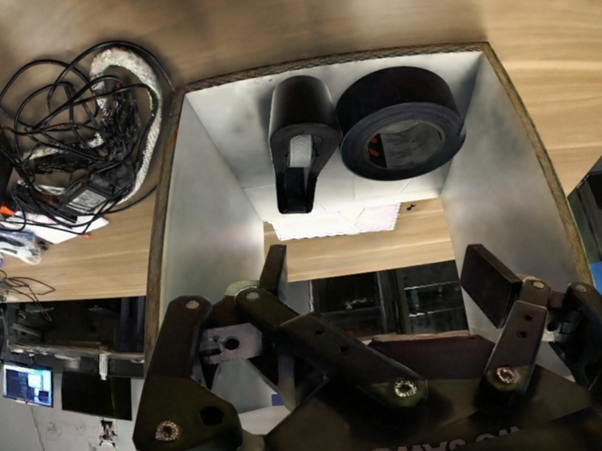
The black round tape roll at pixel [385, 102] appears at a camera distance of 29.1 cm.
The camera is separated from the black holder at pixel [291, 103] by 29.0 cm.
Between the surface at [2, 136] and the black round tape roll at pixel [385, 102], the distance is 44.6 cm.
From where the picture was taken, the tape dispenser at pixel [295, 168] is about 36.7 cm away.
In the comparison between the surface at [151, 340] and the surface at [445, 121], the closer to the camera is the surface at [151, 340].
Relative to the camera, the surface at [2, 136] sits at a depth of 33.8 cm.
